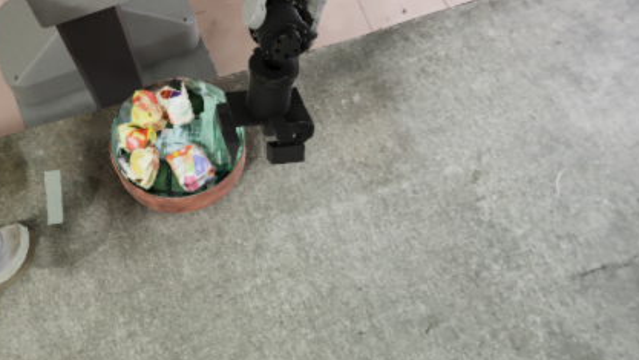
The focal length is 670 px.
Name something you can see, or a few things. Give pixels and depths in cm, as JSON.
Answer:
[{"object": "flat grey strip", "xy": [54, 212], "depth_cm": 112.6}]

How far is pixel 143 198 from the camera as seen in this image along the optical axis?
111.1cm

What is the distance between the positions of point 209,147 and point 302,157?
0.348 meters

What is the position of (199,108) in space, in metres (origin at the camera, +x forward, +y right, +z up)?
(1.173, -0.211, 0.127)

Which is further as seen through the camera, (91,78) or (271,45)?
(91,78)

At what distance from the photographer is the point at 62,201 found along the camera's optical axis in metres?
1.134

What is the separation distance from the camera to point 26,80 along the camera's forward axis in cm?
157.1

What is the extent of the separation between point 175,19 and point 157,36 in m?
0.062

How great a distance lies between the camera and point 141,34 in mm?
1620

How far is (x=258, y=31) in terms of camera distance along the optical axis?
2.569 ft

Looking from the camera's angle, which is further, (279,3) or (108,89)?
(108,89)

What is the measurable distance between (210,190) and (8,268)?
340mm

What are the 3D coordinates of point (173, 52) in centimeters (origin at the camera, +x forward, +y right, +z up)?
(173.3, -38.0, 33.1)

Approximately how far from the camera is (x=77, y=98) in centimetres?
169.2

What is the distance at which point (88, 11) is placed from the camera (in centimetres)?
117.8

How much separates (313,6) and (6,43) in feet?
3.533

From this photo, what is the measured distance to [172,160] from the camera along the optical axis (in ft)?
3.601

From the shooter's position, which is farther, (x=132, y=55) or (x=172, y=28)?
(x=172, y=28)
